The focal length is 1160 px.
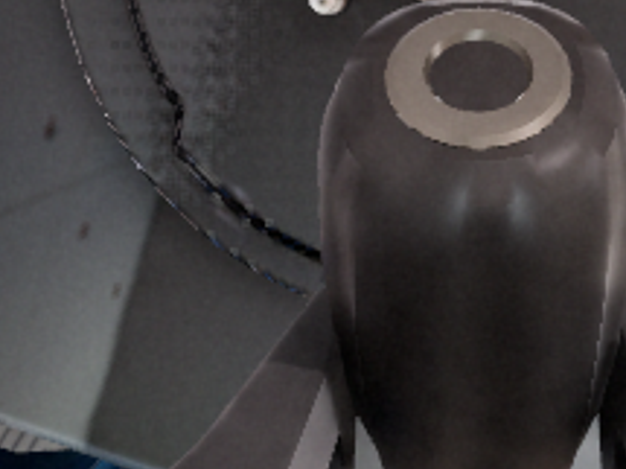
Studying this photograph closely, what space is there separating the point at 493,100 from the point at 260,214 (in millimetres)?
165

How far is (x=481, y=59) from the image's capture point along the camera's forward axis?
8.2 centimetres

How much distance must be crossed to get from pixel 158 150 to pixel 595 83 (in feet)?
0.574

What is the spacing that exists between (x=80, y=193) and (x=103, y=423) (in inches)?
2.02

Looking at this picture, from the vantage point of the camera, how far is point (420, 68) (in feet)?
0.265

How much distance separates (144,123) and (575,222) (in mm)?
177

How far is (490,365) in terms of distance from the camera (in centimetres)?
9.1

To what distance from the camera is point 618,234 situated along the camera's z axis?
0.086 metres

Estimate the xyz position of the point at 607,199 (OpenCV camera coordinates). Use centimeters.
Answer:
(2.1, -0.2, 8.0)

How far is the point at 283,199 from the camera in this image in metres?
0.241

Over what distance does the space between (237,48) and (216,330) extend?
2.45 inches

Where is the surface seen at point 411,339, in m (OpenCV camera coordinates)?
(0.007, 0.008, 0.088)

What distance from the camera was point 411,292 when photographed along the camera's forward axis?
83mm

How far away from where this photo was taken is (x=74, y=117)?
25.2 cm

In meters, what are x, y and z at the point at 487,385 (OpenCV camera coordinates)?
(0.014, 0.012, 0.094)

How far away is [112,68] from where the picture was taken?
9.64 inches

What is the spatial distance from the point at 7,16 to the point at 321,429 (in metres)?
0.177

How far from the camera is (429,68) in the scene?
0.267ft
